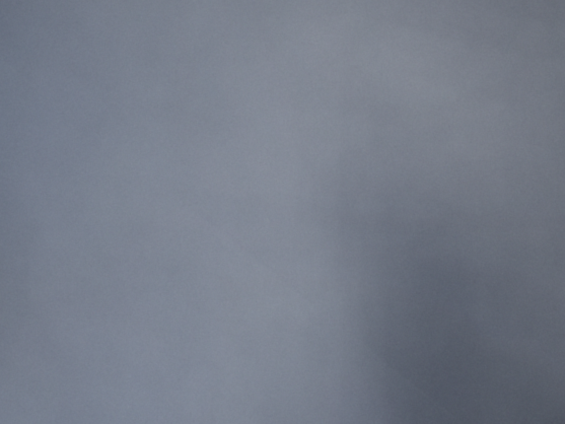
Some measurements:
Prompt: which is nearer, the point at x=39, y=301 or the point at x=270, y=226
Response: The point at x=270, y=226.

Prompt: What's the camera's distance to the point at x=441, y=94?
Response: ~167 mm.

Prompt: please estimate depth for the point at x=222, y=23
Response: ~190 mm.

